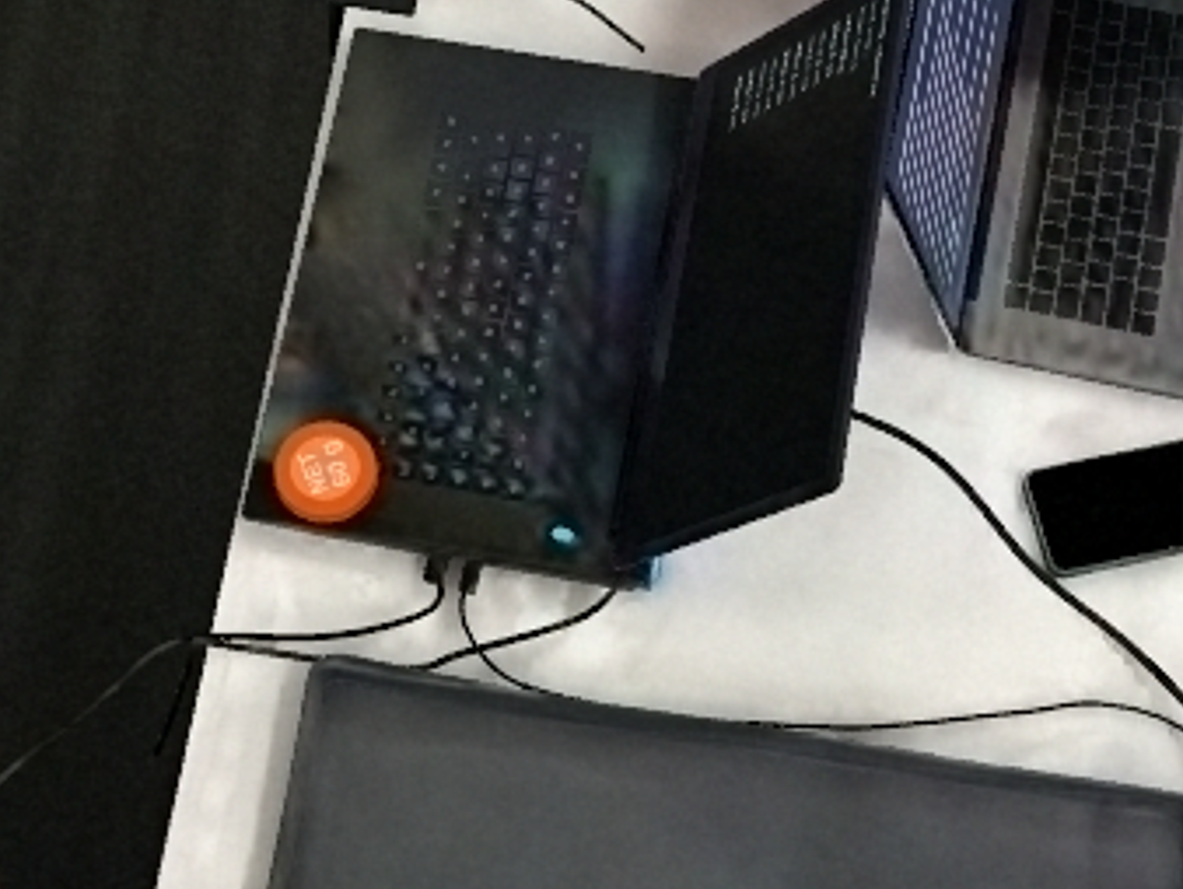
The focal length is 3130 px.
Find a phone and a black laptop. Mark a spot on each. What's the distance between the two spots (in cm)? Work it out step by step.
Phone: pixel (1160, 516), depth ≈ 221.5 cm
Black laptop: pixel (645, 281), depth ≈ 225.0 cm
Gap in the image plane ≈ 39.9 cm
Depth gap = 225.0 - 221.5 = 3.5 cm
Total distance = √(gap in the image plane² + depth gap²) = √(39.9² + 3.5²) = 40.1 cm
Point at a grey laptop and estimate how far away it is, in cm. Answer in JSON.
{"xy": [1149, 239], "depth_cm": 230.8}
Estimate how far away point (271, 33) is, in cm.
322.1
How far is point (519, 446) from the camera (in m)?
2.193
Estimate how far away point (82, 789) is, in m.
2.874
